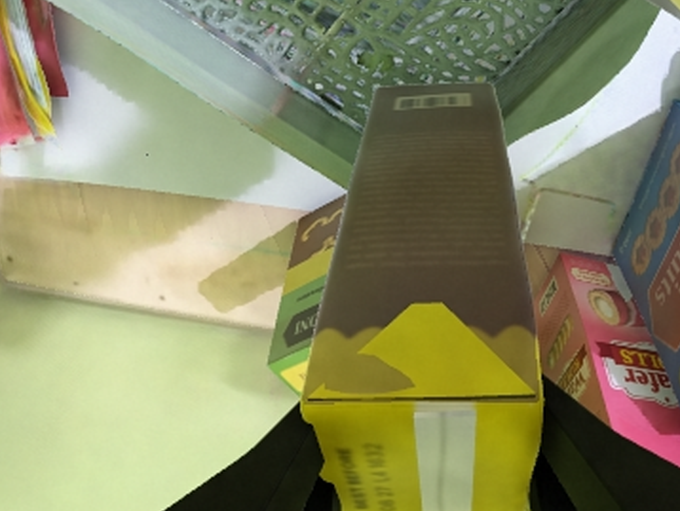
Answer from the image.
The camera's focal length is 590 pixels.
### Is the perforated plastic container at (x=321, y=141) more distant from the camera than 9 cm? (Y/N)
Y

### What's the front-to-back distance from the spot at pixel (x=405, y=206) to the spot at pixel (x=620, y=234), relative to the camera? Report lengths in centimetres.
~30.1 cm

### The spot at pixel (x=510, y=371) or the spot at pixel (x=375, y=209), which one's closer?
the spot at pixel (x=510, y=371)

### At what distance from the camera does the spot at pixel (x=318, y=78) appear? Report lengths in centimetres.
~20.8 cm

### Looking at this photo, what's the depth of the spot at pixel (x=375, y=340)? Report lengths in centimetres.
~9.4 cm

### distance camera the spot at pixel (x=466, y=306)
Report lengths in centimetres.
~9.8 cm

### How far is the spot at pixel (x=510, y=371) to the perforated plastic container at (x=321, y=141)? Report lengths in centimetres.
~14.1 cm

